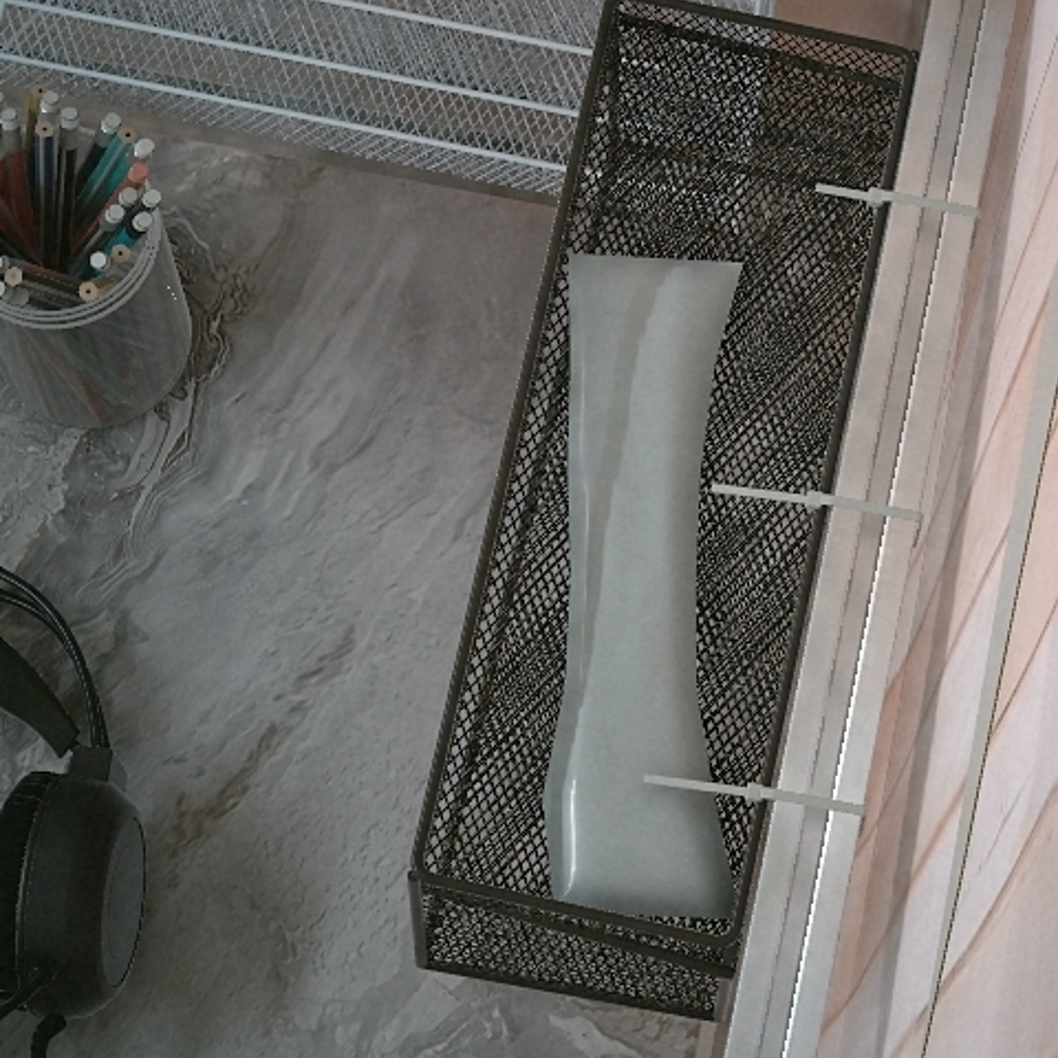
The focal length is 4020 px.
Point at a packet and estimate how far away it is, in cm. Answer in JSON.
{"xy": [657, 347], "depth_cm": 140.5}
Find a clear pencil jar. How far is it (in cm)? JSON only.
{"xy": [60, 360], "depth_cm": 167.3}
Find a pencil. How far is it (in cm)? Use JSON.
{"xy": [65, 150], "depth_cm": 162.8}
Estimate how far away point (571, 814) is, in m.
1.350
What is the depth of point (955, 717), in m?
1.271
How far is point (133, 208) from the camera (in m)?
1.630
